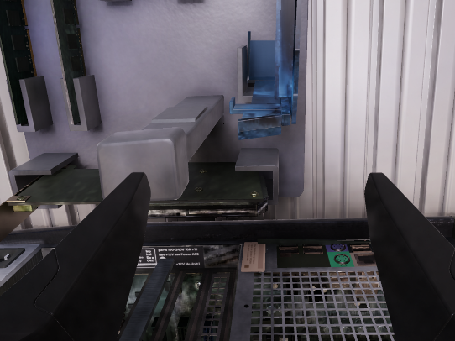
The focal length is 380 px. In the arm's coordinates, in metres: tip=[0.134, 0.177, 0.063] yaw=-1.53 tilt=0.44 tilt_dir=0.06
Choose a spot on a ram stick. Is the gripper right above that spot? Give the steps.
Ram stick: pixel (7, 27)
Going straight down, the gripper lands at: (264, 100)
Gap right in the image ≈ -0.161 m
Gap up in the image ≈ 0.050 m
Image right, in the arm's axes = (cos(yaw), sin(yaw)) = (cos(-1.53), sin(-1.53)) = (0.041, -0.999)
Image up, in the arm's axes = (-sin(yaw), cos(yaw)) = (0.999, 0.041)
Move = gap right · image right + gap up · image up = -0.161 · (0.041, -0.999) + 0.050 · (0.999, 0.041) = (0.043, 0.163) m
New position = tip + move = (0.134, 0.177) + (0.043, 0.163) = (0.177, 0.340) m
Length of the move = √(0.043² + 0.163²) = 0.169 m
Lined up (within 0.02 m)? 0.169 ≥ 0.02, so no
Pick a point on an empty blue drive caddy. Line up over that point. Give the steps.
Empty blue drive caddy: pixel (278, 76)
Going straight down, the gripper lands at: (264, 100)
Gap right in the image ≈ 0.007 m
Gap up in the image ≈ 0.031 m
Image right, in the arm's axes = (cos(yaw), sin(yaw)) = (cos(-1.53), sin(-1.53)) = (0.041, -0.999)
Image up, in the arm's axes = (-sin(yaw), cos(yaw)) = (0.999, 0.041)
Move = gap right · image right + gap up · image up = 0.007 · (0.041, -0.999) + 0.031 · (0.999, 0.041) = (0.031, -0.006) m
New position = tip + move = (0.134, 0.177) + (0.031, -0.006) = (0.165, 0.171) m
Length of the move = √(0.031² + (-0.006)²) = 0.032 m
Already lined up (within 0.02 m)? 0.032 ≥ 0.02, so no
